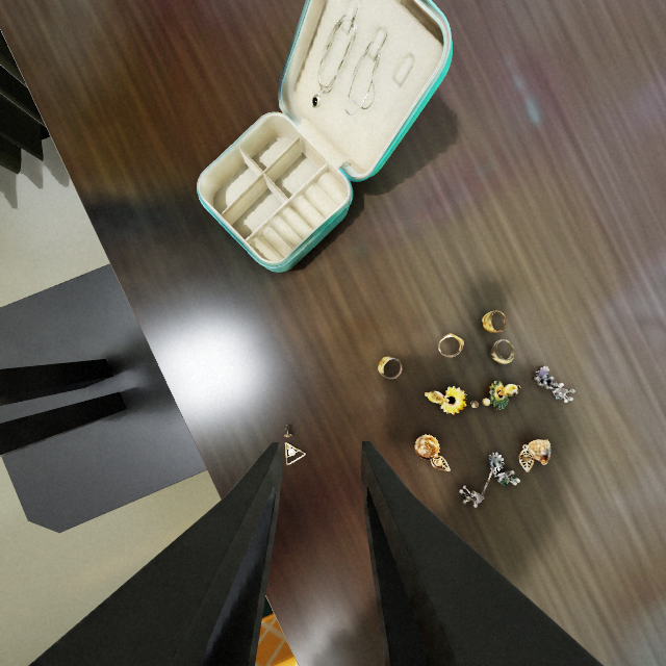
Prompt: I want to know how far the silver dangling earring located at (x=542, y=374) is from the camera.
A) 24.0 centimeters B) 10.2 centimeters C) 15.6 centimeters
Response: A

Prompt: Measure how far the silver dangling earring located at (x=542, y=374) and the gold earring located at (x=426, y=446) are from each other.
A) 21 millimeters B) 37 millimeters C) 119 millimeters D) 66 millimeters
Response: C

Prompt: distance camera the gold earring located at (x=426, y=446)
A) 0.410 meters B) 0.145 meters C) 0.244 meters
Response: C

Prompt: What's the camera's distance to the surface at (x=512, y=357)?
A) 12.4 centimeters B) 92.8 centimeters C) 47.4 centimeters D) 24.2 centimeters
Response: D

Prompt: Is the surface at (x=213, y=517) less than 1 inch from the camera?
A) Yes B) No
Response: B

